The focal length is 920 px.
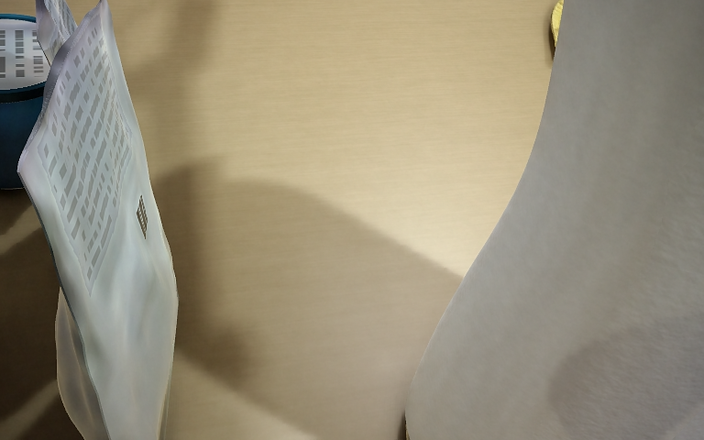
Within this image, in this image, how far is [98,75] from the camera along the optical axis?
0.389 metres

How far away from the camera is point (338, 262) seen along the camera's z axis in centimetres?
57.5

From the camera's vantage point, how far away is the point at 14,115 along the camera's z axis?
0.542m

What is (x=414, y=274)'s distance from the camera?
577 millimetres

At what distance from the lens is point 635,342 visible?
0.347 m

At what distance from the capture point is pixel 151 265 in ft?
1.402

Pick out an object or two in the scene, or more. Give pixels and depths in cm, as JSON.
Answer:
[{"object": "white plastic bag", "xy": [63, 160], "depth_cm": 32.5}]

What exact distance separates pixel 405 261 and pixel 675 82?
0.309 metres

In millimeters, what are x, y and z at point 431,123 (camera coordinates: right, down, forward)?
(61, -74, 706)

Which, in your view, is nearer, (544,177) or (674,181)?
(674,181)

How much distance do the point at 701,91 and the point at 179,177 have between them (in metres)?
0.398

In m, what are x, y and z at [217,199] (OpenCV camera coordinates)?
(-0.088, -0.014, 0.604)

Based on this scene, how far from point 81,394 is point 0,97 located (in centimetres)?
22.9

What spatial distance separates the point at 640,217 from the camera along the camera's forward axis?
0.318 metres

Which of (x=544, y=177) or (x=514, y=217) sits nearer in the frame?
(x=544, y=177)

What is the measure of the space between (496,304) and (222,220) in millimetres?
250

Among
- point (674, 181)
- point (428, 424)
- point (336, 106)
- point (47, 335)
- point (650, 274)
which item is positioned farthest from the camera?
point (336, 106)

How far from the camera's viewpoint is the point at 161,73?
70.5 cm
